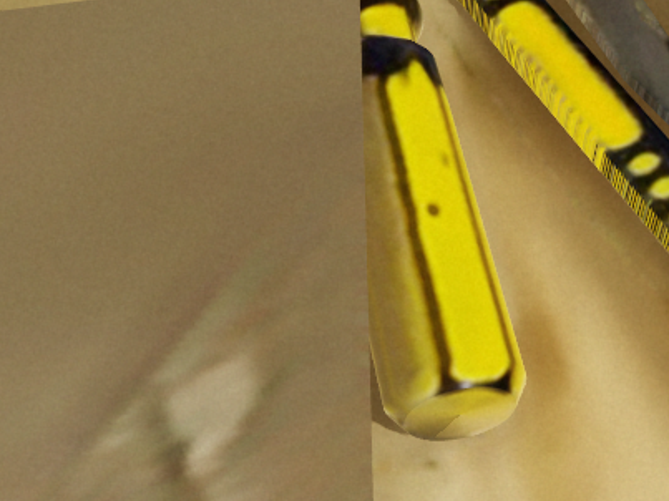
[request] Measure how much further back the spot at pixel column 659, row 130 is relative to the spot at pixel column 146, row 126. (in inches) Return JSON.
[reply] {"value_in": 4.2}
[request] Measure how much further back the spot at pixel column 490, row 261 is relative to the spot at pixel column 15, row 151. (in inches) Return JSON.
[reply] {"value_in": 3.4}
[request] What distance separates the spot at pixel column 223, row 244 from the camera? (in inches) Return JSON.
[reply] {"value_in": 3.8}
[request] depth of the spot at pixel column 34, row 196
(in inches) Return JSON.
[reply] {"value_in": 3.5}
